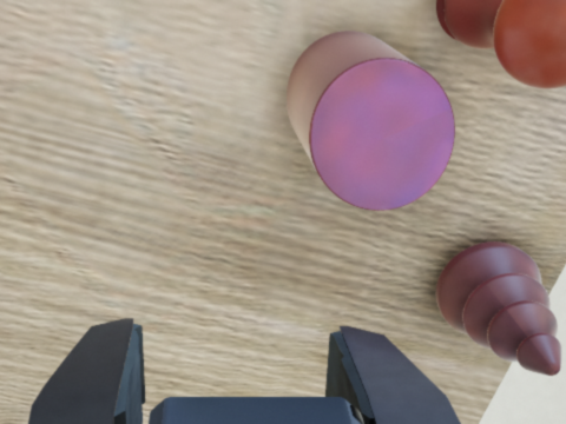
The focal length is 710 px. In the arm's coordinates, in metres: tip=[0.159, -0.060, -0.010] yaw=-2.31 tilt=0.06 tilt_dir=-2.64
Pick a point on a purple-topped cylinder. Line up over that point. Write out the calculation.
Purple-topped cylinder: at (364, 146)
Where the gripper would land: (216, 230)
Offset right in the picture ~ 0.036 m
Offset up in the picture ~ 0.041 m
Picture right, in the arm's axes = (cos(yaw), sin(yaw)) = (cos(-2.31), sin(-2.31)) = (-0.674, -0.739)
Picture up, in the arm's axes = (-sin(yaw), cos(yaw)) = (0.739, -0.674)
Move = offset right * picture right + offset up * picture up = 0.036 * (-0.674, -0.739) + 0.041 * (0.739, -0.674) = (0.006, -0.054) m
New position = tip + move = (0.159, -0.060) + (0.006, -0.054) = (0.165, -0.114) m
Length of the move = sqrt(0.006**2 + (-0.054)**2) = 0.054 m
Lined up before the move (within 0.02 m)? 0.054 >= 0.02, so no
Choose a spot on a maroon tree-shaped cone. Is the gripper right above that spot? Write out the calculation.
Maroon tree-shaped cone: at (506, 289)
Where the gripper would land: (216, 230)
Offset right in the picture ~ 0.088 m
Offset up in the picture ~ -0.010 m
Picture right, in the arm's axes = (cos(yaw), sin(yaw)) = (cos(-2.31), sin(-2.31)) = (-0.674, -0.739)
Picture up, in the arm's axes = (-sin(yaw), cos(yaw)) = (0.739, -0.674)
Move = offset right * picture right + offset up * picture up = 0.088 * (-0.674, -0.739) + (-0.010) * (0.739, -0.674) = (-0.067, -0.058) m
New position = tip + move = (0.159, -0.060) + (-0.067, -0.058) = (0.092, -0.118) m
Length of the move = sqrt((-0.067)**2 + (-0.058)**2) = 0.089 m
Lined up (within 0.02 m)? 0.089 >= 0.02, so no
